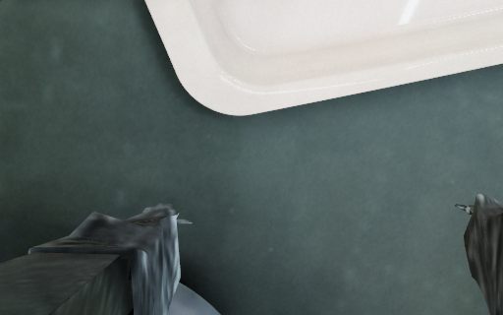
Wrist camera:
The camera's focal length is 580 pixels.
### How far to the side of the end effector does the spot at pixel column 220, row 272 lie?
left by 25 mm

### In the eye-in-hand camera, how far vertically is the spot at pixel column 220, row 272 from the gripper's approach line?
down by 80 mm

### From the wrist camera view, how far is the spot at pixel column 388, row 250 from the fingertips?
121 mm

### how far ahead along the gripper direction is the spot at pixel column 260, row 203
89 mm

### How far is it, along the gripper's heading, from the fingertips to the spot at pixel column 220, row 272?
89 mm

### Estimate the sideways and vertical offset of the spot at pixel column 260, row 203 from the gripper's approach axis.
left by 10 mm, down by 50 mm

